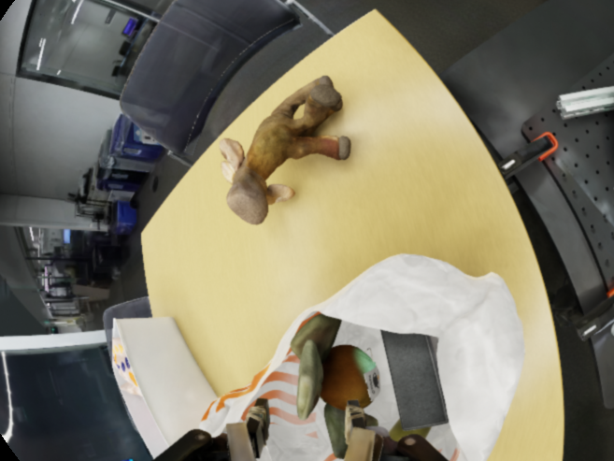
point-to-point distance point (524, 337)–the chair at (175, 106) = 87 centimeters
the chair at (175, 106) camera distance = 62 centimeters
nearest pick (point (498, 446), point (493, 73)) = point (498, 446)
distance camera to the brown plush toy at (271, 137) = 28 centimeters
